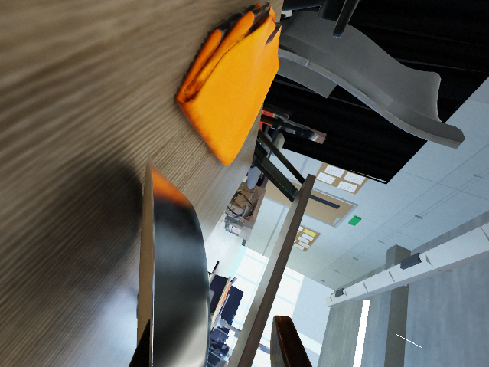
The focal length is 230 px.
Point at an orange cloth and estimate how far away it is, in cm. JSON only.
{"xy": [223, 116], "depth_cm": 21.7}
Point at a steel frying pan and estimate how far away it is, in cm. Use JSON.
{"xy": [164, 290], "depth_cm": 6.8}
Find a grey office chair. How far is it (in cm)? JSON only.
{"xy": [352, 63], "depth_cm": 79.3}
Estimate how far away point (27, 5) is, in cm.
7.2
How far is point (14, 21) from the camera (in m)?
0.071
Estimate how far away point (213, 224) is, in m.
0.411
